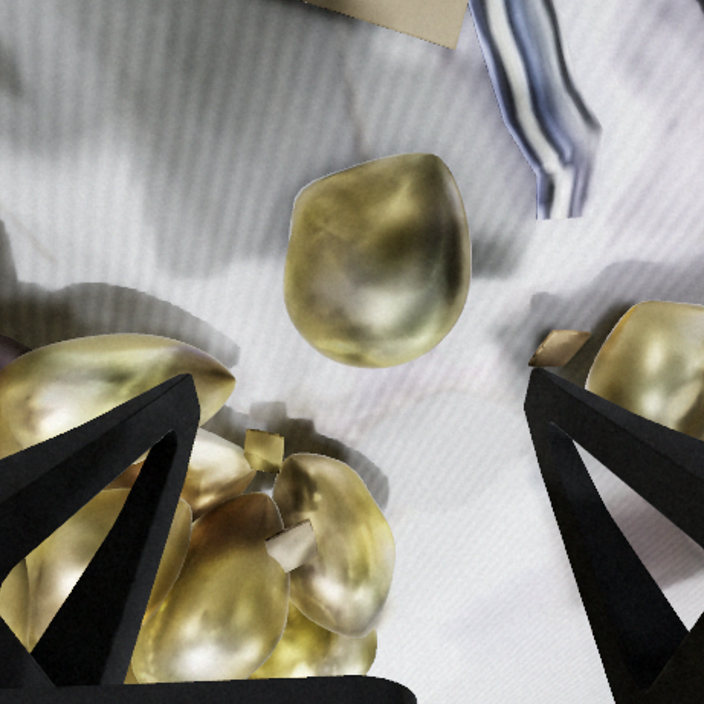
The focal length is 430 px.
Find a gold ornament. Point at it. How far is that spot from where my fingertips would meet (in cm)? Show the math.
Where the fingertips would meet: at (363, 390), depth: about 11.6 cm
Gold ornament: at (347, 290), depth: about 14.6 cm
Ahead = object depth - fingertip depth = 14.6 - 11.6 = 3.0 cm
Right of the fingertips: about -0.6 cm
Down from the fingertips: about -2.7 cm
Total distance = sqrt(ahead^2 + right^2 + down^2) = sqrt(3.0^2 + (-0.6)^2 + (-2.7)^2) = 4.1 cm
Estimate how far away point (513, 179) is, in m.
0.159
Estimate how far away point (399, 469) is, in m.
0.235
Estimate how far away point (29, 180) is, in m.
0.155
